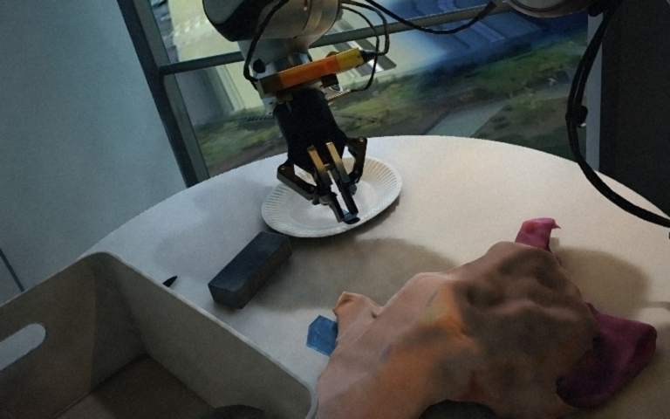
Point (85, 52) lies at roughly 1.75 m from the camera.
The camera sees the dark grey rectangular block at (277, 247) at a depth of 0.90 m.
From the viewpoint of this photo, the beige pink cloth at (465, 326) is 0.63 m away.
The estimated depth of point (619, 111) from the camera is 2.29 m.
